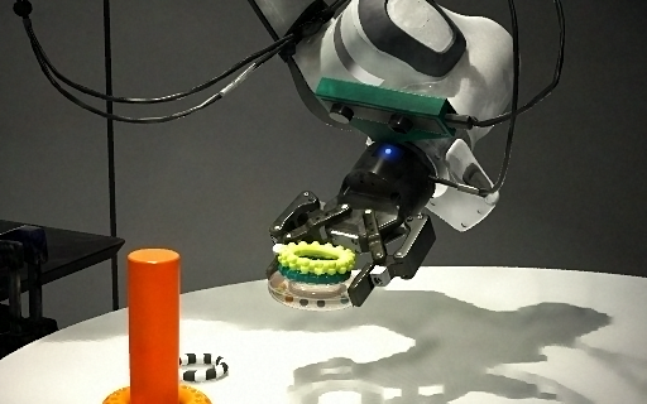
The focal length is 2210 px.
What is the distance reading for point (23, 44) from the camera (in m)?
3.338

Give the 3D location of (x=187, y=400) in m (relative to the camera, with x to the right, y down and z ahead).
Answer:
(-0.108, 0.158, 1.749)

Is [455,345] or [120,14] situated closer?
[455,345]

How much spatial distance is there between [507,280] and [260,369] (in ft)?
1.227

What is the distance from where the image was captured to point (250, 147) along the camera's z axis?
135.43 inches

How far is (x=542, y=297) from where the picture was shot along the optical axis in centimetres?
225.3

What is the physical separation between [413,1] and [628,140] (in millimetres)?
1543

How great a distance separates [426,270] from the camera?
2356mm

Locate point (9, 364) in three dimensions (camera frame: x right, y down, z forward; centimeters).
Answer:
(-29.5, 15.2, 207.2)

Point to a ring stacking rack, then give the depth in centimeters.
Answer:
[151,345], 171.3 centimeters

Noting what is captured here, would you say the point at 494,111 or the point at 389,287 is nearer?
the point at 494,111

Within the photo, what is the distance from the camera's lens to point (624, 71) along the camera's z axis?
11.553 ft

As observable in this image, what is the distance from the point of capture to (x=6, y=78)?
334.6cm

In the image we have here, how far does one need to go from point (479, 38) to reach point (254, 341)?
0.362 metres

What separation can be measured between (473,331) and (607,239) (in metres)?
1.473

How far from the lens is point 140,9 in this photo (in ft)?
11.016

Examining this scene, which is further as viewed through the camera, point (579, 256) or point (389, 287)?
point (579, 256)

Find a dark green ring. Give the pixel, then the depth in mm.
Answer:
(314, 279), 1926 mm

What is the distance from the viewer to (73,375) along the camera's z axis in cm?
203.7
